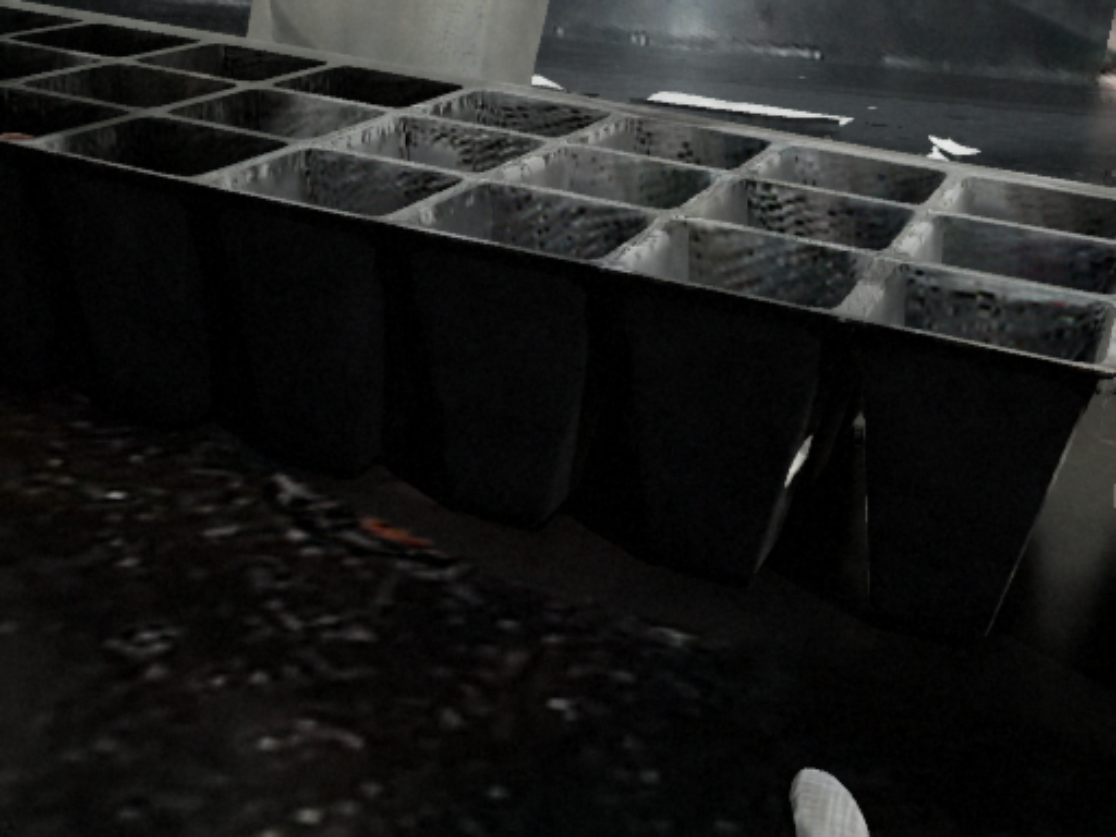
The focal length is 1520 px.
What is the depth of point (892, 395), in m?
0.163
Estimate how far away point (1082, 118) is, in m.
0.486
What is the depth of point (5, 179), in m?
0.203
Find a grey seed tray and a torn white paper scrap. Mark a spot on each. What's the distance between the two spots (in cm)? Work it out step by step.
Grey seed tray: at (413, 188), depth ≈ 20.4 cm
Torn white paper scrap: at (672, 99), depth ≈ 44.0 cm
Offset in the image plane ≈ 8.1 cm
Depth offset = 44.0 − 20.4 = 23.6 cm
Total distance = √(offset in the image plane² + depth offset²) = √(8.1² + 23.6²) = 25.0 cm
